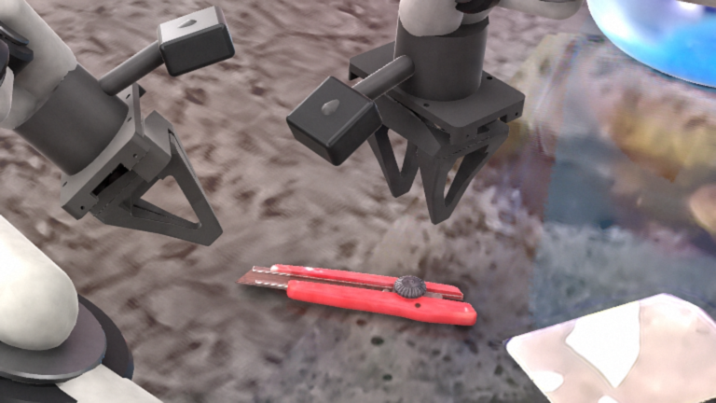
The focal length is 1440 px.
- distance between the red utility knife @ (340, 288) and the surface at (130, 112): 20.4 cm
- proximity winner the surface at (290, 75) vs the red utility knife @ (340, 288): the red utility knife @ (340, 288)
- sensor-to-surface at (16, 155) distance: 110.9 cm
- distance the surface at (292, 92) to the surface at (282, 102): 1.8 cm
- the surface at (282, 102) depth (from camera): 120.2 cm
